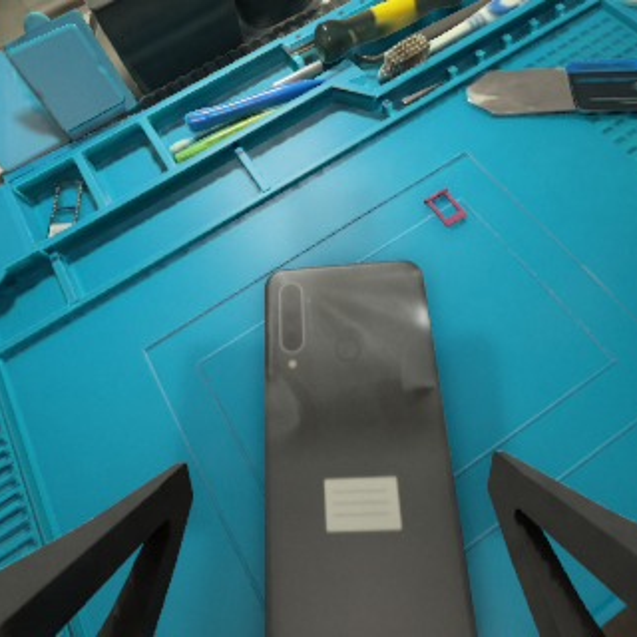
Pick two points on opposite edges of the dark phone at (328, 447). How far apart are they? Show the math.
True size ≈ 7.4 cm
Edges: (264, 447), (449, 447)
Size in pixels = 449 - 264 = 185 px
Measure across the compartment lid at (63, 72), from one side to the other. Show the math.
True size ≈ 4.3 cm
Edges: (34, 92), (101, 48)
Size in pixels = √((101 - 34)² + (92 - 48)²) = 80 px
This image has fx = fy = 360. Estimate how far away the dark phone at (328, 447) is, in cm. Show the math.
Distance = focal length × true size / size in pixels = 360 × 7.4 / 185 = 14.4 cm
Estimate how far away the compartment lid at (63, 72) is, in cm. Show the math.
Distance = focal length × true size / size in pixels = 360 × 4.3 / 80 = 19.4 cm
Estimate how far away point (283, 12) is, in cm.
23.3
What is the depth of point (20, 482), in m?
0.160
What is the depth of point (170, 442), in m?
0.160
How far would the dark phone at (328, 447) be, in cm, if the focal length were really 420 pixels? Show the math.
Distance = focal length × true size / size in pixels = 420 × 7.4 / 185 = 16.8 cm
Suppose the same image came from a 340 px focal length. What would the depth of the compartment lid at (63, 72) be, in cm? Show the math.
Distance = focal length × true size / size in pixels = 340 × 4.3 / 80 = 18.3 cm
